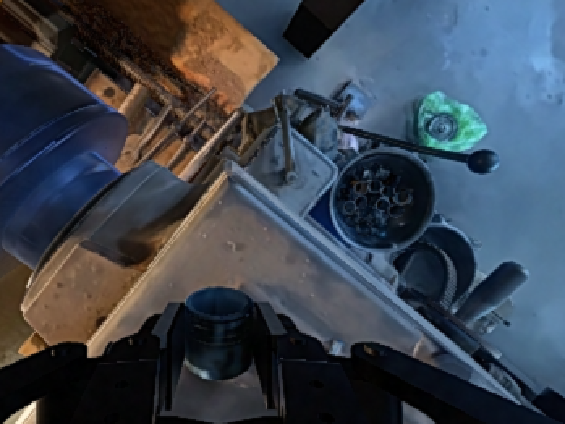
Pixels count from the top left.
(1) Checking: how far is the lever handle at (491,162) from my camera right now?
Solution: The depth is 0.58m.
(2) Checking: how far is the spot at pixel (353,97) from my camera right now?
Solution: The depth is 1.23m.
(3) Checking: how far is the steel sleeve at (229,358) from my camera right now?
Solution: The depth is 0.11m.
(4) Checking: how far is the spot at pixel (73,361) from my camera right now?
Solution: The depth is 0.06m.
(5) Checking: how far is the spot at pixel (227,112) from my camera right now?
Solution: The depth is 0.76m.
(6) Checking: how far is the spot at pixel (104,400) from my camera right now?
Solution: The depth is 0.05m.
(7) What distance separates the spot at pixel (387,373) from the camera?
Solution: The depth is 0.08m.
